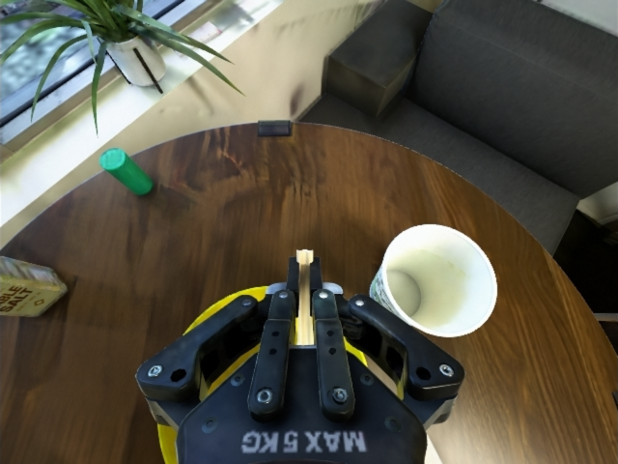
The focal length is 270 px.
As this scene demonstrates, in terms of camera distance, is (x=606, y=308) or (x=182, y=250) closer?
(x=182, y=250)

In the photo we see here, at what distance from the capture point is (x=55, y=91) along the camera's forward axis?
0.635 m

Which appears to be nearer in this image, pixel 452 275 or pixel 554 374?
pixel 452 275

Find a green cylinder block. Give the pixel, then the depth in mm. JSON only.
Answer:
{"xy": [126, 172], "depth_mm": 316}

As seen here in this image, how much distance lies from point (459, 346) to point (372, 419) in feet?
0.859

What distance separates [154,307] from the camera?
31.2 centimetres

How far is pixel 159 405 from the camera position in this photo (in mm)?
102

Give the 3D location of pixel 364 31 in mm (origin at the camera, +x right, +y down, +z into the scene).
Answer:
(236, -852, 1159)

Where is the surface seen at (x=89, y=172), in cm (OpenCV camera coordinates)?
(-51.5, -13.9, 63.9)

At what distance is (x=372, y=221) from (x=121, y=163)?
30.1 centimetres

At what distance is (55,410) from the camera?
0.906 ft

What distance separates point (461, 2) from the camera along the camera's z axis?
37.86 inches

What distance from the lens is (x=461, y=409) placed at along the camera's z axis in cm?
28.0

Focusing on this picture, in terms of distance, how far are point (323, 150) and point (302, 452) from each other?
356 millimetres

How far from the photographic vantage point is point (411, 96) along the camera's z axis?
123.9cm

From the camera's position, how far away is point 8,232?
0.575 m

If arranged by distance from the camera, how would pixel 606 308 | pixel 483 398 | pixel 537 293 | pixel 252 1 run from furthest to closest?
1. pixel 606 308
2. pixel 252 1
3. pixel 537 293
4. pixel 483 398

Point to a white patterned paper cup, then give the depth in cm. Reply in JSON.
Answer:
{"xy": [448, 265], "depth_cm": 25.8}

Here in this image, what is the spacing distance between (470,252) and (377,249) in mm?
122

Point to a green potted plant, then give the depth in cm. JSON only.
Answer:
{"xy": [144, 64], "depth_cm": 59.8}
